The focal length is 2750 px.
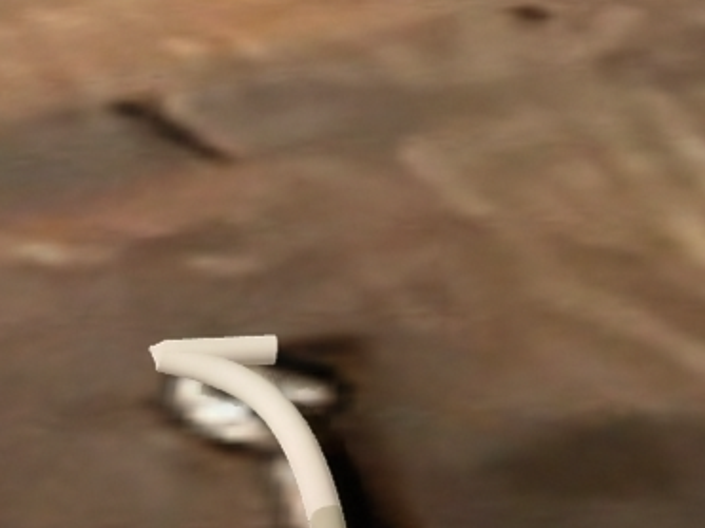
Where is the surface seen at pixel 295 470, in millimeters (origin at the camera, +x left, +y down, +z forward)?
(5, 19, 249)

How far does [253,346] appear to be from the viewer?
10.28 inches

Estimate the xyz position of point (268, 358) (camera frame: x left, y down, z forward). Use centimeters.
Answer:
(0.8, 0.9, 26.1)

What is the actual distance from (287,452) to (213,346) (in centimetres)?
1.5

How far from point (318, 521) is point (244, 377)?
21 millimetres

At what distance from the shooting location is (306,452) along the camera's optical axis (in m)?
0.250

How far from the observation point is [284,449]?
252mm

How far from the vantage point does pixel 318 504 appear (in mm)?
244

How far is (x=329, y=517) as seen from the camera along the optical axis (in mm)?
243

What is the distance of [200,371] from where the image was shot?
26.0 cm

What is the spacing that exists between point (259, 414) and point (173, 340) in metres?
0.012

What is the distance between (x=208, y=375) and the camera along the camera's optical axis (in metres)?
0.260

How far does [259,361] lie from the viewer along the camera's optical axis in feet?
0.858
